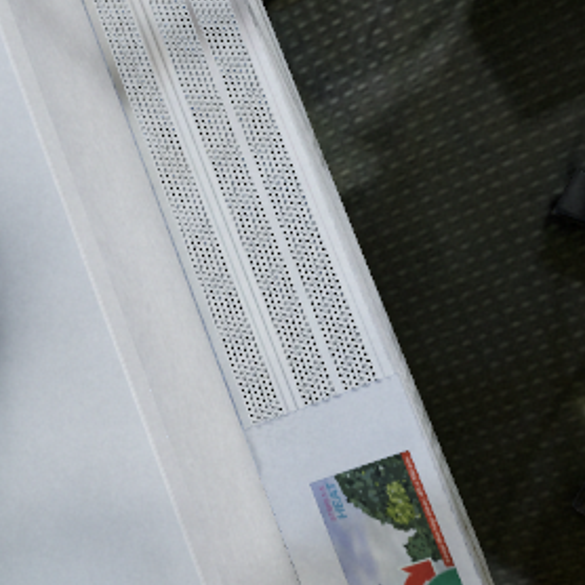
Query: Compared with the spot at pixel column 72, row 148, is the spot at pixel column 508, row 304 farther from the camera? Answer in JSON.
Result: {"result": true}
Query: Which object lies further away from the lens, the spot at pixel column 76, row 104 or the spot at pixel column 457, row 428? Answer in JSON.
Result: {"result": "spot at pixel column 457, row 428"}
Query: what is distance of the spot at pixel column 89, row 32 to the camera
[metres] Round it. Answer in JSON.
Result: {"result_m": 0.47}
Query: Could you work out the distance between the spot at pixel column 89, row 32 and the spot at pixel column 72, row 148? [metres] Round it. Answer in JSON.
Result: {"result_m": 0.17}
Query: Next: the spot at pixel column 146, row 386 or the spot at pixel column 495, row 245, which is closer to the camera? Answer in JSON.
Result: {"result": "spot at pixel column 146, row 386"}
Query: how far the spot at pixel column 76, row 104 from the spot at pixel column 495, row 245
[metres] Round it. Answer in JSON.
Result: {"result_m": 0.77}
Query: Taking depth into account, what's the distance between the spot at pixel column 146, row 386 and the spot at pixel column 457, row 428? [metres] Round it. Answer in JSON.
Result: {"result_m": 0.80}
